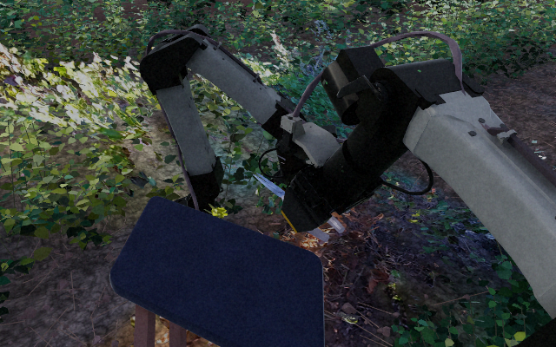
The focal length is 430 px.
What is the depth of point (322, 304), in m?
0.504
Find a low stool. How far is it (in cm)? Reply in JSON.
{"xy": [166, 271], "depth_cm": 54.5}
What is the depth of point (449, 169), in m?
0.352
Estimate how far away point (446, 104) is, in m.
0.352
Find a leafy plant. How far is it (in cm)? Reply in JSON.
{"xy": [213, 105], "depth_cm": 101.5}
